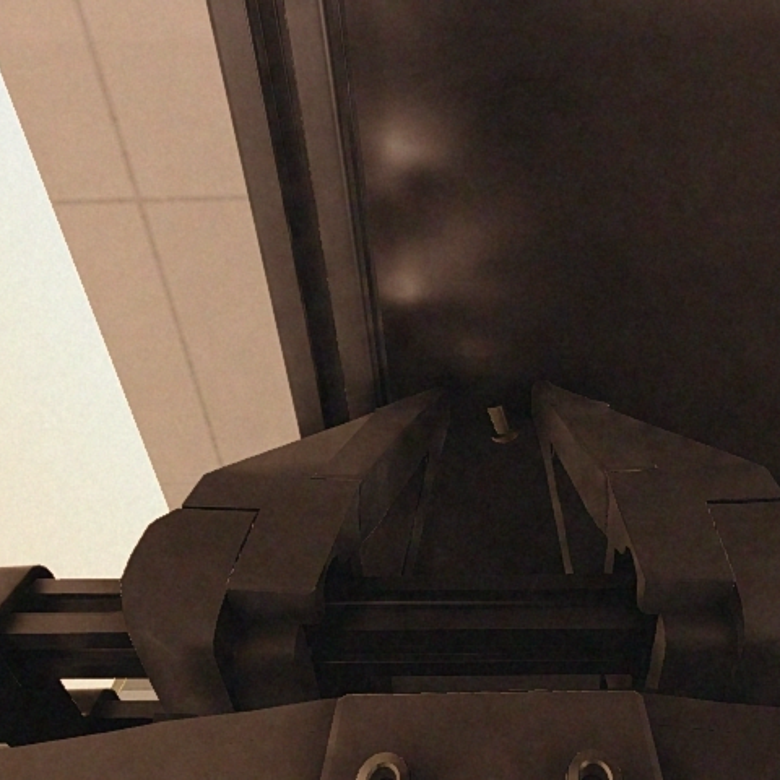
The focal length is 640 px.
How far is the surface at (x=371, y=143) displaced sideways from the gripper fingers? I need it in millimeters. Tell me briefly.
Just about 26 mm left.

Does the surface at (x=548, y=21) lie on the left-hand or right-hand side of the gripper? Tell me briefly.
Right for the surface at (x=548, y=21).

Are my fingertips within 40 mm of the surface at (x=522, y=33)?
nope

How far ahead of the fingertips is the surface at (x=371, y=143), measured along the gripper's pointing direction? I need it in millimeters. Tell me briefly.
Looks like 5 mm.

